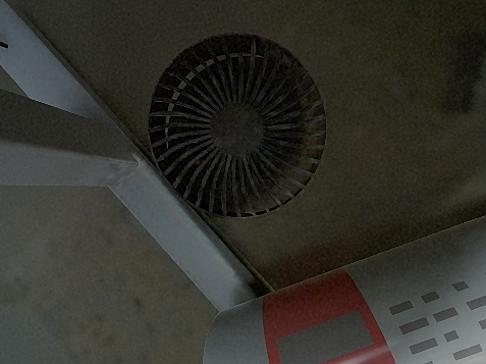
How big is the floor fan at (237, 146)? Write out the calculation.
Actual span ≈ 20.3 cm
Endpoints: (237, 32), (237, 219)
Apparent span = 219 − 32 = 187 px
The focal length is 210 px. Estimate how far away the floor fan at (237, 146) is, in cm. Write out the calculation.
Depth = focal length × actual span ÷ apparent span = 210 × 20.3 ÷ 187 = 22.8 cm
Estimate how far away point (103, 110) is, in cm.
29.8
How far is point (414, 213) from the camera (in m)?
0.293
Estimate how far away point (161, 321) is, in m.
0.326
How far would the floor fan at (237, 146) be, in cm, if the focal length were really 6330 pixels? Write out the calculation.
Depth = focal length × actual span ÷ apparent span = 6330 × 20.3 ÷ 187 = 687.2 cm
